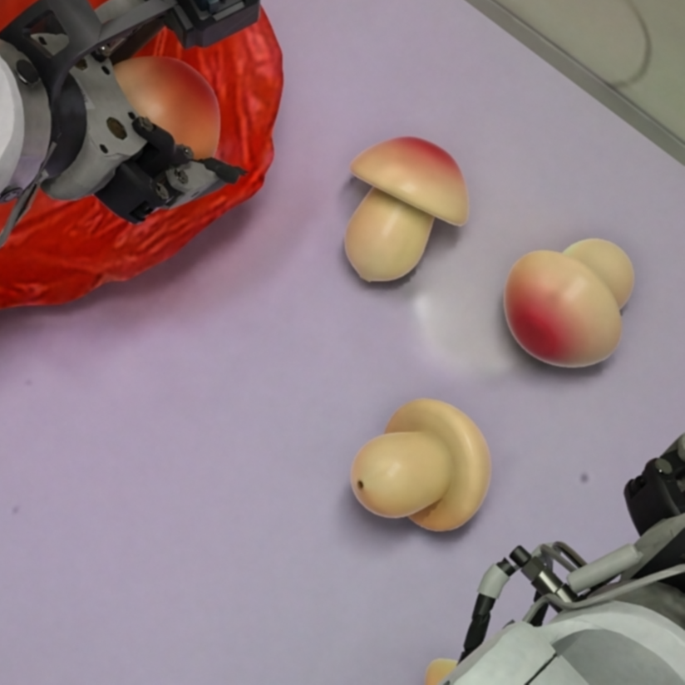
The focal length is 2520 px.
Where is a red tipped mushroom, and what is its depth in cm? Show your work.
Location: (548, 293)
Edges: (507, 320), (631, 292)
Apparent span = √((631 − 507)² + (320 − 292)²) = 127 px
Physical span ≈ 6.8 cm
Distance = focal length × physical span ÷ apparent span = 2520 × 6.8 ÷ 127 = 134.9 cm
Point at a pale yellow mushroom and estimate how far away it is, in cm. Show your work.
Location: (396, 465)
Edges: (364, 445), (489, 481)
Apparent span = √((489 − 364)² + (481 − 445)²) = 130 px
Physical span ≈ 6.5 cm
Distance = focal length × physical span ÷ apparent span = 2520 × 6.5 ÷ 130 = 126.0 cm
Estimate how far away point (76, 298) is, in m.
1.311
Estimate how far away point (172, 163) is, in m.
1.194
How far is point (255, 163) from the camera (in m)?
1.294
